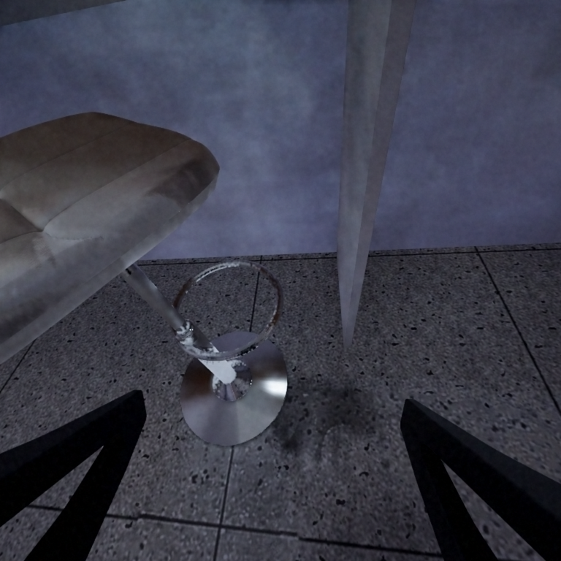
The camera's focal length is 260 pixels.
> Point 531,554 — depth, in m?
Seen from the camera, point 531,554 lies at a depth of 0.605 m.
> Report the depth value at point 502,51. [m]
Looking through the camera, point 502,51 is about 0.639 m away.
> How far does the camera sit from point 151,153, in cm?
From the lens, point 151,153 is about 36.1 cm away.
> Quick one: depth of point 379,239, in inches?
Looking through the camera, point 379,239 is about 45.7 in away.
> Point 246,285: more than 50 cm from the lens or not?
Yes
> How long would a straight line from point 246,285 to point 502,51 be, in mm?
distance from point 246,285 to point 502,51 is roughly 1062 mm
